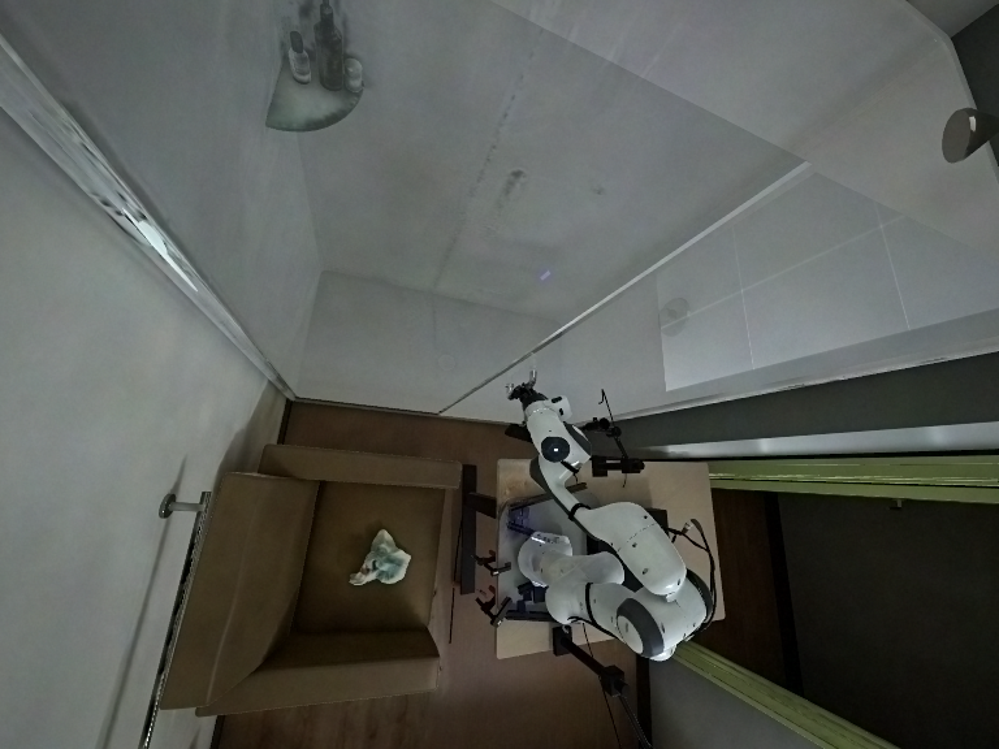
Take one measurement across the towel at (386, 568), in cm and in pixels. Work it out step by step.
Actual size ≈ 16.7 cm
Opposite edges: (367, 556), (401, 578)
Apparent size = √((401 - 367)² + (578 - 556)²) = 40 px
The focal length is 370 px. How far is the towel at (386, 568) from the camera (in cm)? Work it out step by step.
Depth = focal length · actual size / apparent size = 370 · 16.7 / 40 = 154.5 cm
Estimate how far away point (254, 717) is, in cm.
159.1
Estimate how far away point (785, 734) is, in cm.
149.2
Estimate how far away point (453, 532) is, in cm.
205.1
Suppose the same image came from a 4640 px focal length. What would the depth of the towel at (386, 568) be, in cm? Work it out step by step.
Depth = focal length · actual size / apparent size = 4640 · 16.7 / 40 = 1937.2 cm
